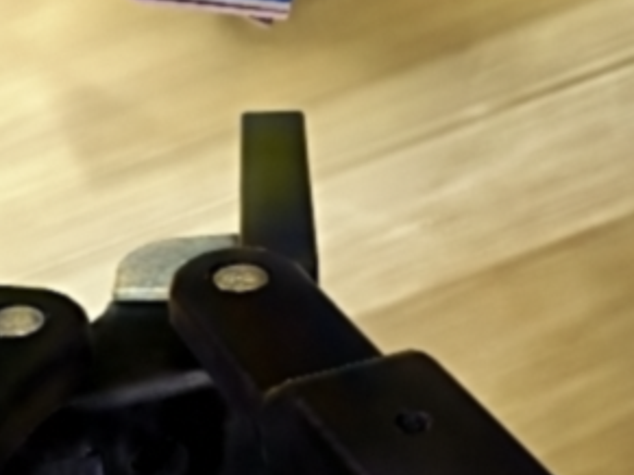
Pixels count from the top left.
The estimated depth of pixel (465,240) from the camera is 11.2 inches.
In camera coordinates, pixel (336,188) has a depth of 11.1 inches.
In this image, the depth of pixel (129,57) is roughly 11.0 inches.
Taking depth into account, pixel (129,57) and pixel (164,299) are 6.0 inches apart.
